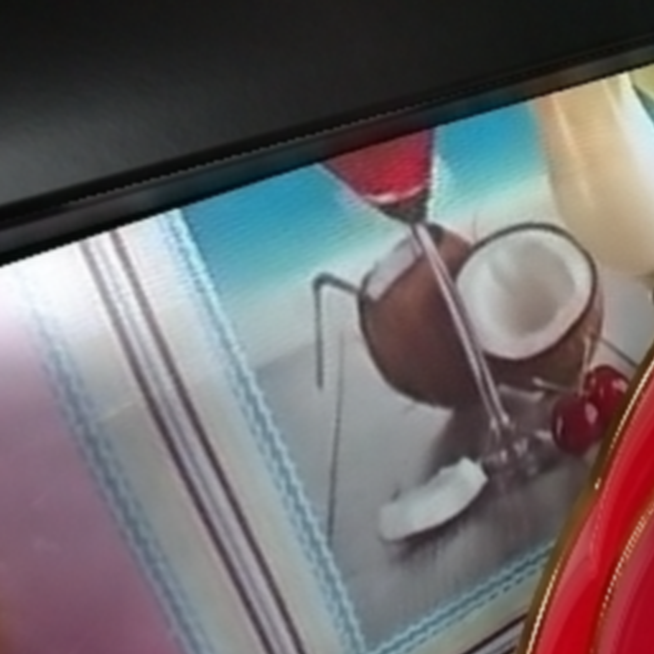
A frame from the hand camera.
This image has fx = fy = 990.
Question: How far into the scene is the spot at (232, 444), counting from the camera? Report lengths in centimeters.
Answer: ~13.2 cm

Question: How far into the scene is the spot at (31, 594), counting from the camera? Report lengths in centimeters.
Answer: ~12.1 cm

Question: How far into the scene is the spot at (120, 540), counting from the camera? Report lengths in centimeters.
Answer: ~12.6 cm

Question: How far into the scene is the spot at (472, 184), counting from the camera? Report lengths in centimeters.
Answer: ~15.2 cm

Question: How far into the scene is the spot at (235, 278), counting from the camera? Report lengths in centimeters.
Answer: ~13.6 cm

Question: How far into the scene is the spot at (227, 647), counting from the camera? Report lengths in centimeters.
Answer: ~12.9 cm

